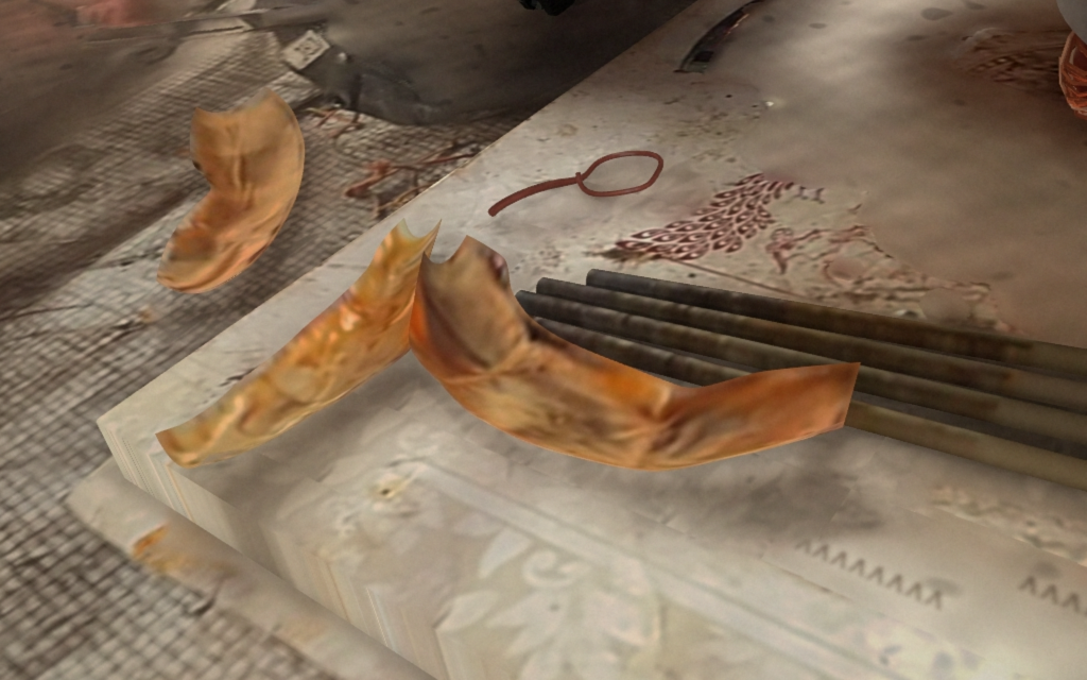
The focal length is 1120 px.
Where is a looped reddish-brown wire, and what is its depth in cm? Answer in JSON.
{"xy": [643, 153], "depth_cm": 24.3}
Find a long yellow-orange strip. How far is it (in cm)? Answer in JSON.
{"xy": [380, 308], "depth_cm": 21.0}
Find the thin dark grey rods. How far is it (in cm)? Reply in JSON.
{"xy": [617, 322], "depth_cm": 19.4}
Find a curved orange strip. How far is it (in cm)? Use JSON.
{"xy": [472, 356], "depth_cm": 19.5}
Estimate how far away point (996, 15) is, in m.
0.28
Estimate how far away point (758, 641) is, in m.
0.14
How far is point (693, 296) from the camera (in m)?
0.20
